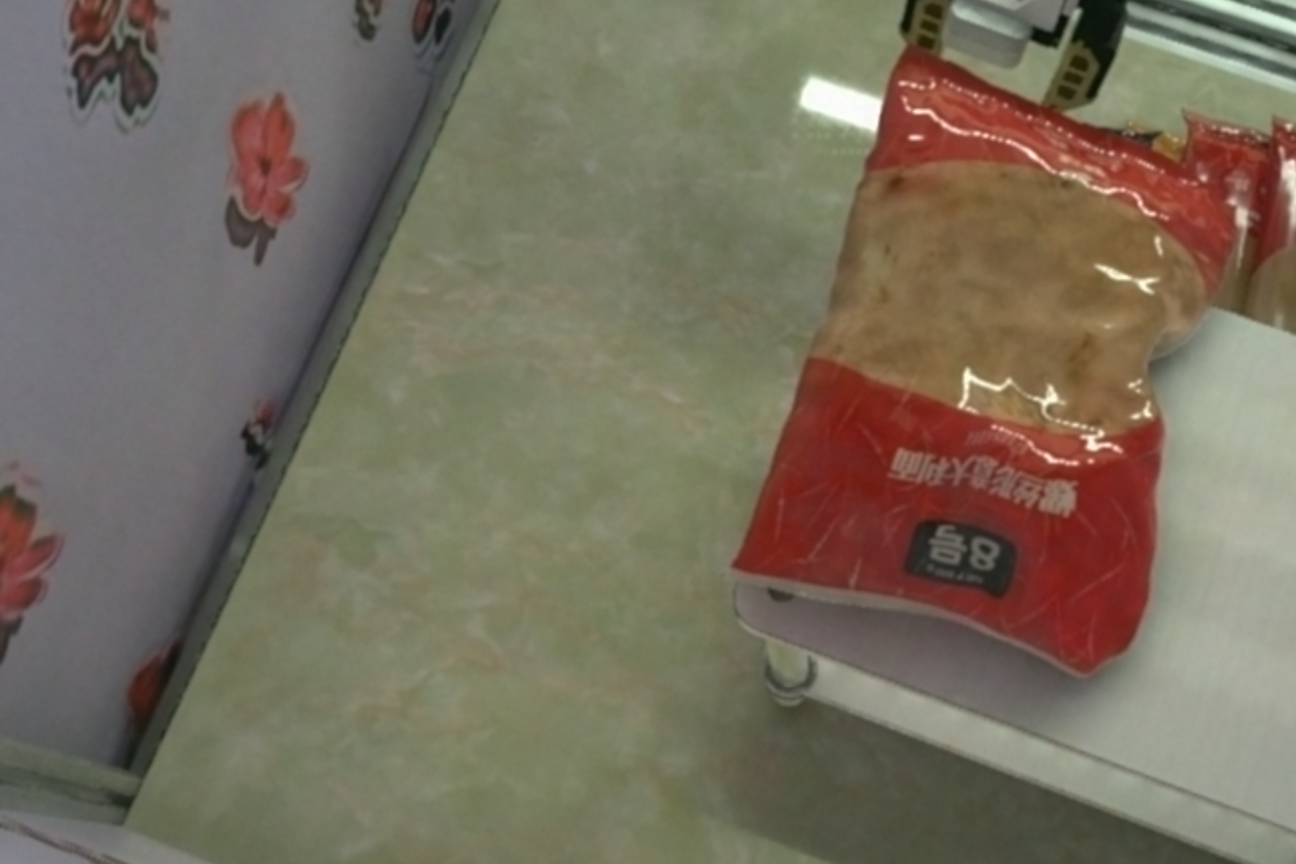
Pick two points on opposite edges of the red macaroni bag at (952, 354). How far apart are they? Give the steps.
True span ~ 14.2 cm
Endpoints: (826, 312), (1167, 427)
Span in pixels = sqrt((1167 - 826)**2 + (427 - 312)**2) = 360 px
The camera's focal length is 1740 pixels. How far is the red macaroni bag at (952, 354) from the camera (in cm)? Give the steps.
Depth = focal length * true span / span in pixels = 1740 * 14.2 / 360 = 68.6 cm
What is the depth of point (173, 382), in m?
0.976
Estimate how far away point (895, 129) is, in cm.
70.2
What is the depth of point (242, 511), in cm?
113.4
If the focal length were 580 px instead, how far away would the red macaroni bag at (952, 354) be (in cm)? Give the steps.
Depth = focal length * true span / span in pixels = 580 * 14.2 / 360 = 22.9 cm
